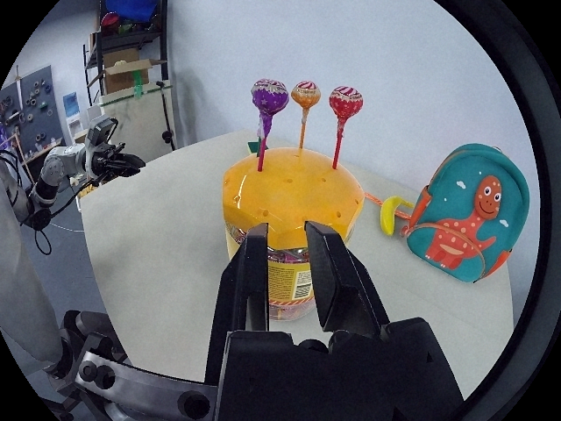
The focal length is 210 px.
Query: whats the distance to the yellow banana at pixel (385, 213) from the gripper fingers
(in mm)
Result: 426 mm.
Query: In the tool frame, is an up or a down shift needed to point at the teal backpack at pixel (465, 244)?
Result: Down.
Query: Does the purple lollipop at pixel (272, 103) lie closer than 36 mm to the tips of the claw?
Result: No.
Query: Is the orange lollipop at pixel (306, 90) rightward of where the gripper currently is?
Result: Yes.
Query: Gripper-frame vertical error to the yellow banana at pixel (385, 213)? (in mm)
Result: 174 mm down.
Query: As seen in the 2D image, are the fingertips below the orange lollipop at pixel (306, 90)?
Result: Yes.
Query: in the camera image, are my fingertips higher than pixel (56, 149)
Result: No.
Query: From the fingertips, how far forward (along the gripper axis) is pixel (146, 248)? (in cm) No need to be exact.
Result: 21 cm.
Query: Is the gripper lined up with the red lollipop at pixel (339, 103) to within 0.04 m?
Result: No.
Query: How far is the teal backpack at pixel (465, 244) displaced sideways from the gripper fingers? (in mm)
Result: 373 mm right.
